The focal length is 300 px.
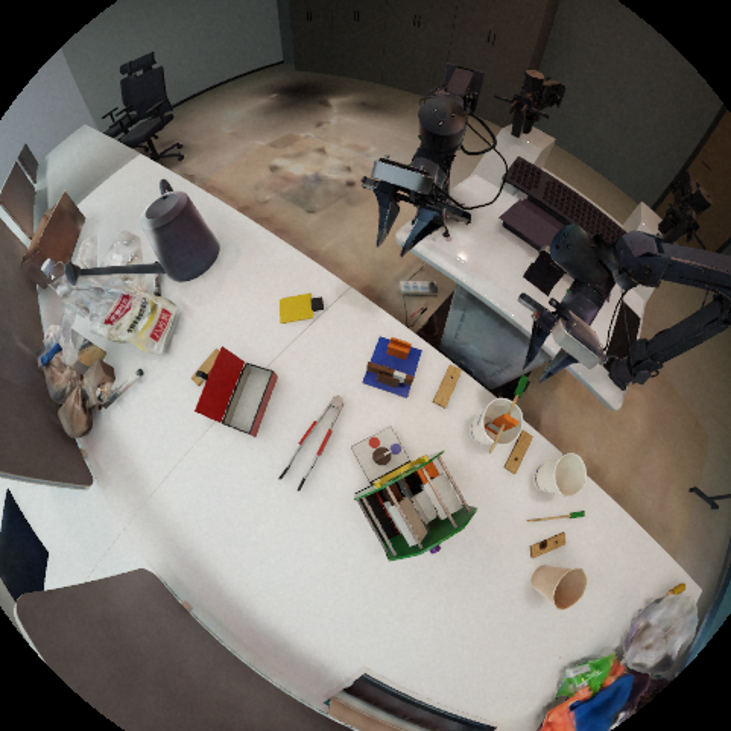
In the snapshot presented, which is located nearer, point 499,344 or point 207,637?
point 207,637

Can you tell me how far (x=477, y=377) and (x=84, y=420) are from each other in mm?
1288

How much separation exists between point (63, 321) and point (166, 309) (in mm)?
246

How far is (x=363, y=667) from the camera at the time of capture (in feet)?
1.130

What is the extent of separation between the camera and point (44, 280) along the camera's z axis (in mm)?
611

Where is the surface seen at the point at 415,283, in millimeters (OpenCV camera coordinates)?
(254, -416, 1487)

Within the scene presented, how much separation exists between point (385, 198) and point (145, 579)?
2.404ft

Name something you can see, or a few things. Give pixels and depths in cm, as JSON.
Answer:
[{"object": "watering can", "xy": [164, 228], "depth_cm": 48.0}, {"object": "plain tan paper cup", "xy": [570, 582], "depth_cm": 35.1}, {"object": "red box", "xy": [249, 417], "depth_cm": 50.9}, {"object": "green rack", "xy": [426, 503], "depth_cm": 38.8}]

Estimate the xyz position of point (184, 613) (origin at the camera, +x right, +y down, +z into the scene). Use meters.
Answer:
(-0.319, 0.437, 0.340)

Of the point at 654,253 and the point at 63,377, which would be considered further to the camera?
the point at 63,377

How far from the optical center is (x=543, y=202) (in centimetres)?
69.6

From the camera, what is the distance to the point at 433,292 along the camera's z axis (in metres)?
1.487

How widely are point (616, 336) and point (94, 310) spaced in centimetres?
119.6

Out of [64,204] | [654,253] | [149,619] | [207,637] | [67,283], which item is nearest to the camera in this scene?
[654,253]

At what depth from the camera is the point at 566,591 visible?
34.5 cm

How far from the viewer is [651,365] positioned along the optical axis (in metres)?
0.422

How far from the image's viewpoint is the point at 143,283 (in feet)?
2.031

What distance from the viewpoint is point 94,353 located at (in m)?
0.512
